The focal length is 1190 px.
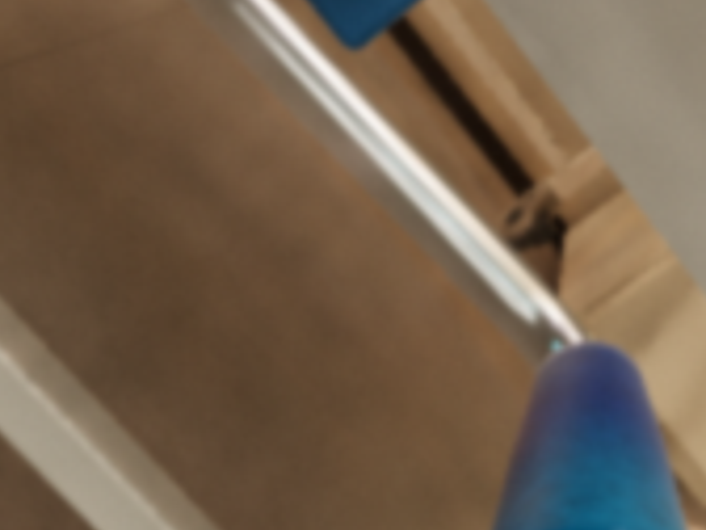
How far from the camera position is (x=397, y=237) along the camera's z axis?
1.648m

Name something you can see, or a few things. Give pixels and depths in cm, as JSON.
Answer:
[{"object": "blue handled bed crank", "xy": [582, 447], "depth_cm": 14.0}]

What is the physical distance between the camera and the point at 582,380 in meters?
0.166

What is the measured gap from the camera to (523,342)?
193 millimetres

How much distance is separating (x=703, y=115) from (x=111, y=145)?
2.832ft

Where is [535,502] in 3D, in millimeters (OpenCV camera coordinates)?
(20, 26, 129)

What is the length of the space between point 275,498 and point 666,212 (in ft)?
2.185

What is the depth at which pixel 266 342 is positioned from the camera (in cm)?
113.8

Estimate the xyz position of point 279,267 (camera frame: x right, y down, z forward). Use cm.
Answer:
(-7.2, 0.4, 127.2)

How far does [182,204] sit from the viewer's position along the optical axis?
3.894ft

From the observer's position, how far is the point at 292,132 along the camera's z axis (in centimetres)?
157.2

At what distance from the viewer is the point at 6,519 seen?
2.392ft

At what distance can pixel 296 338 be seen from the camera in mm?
1194
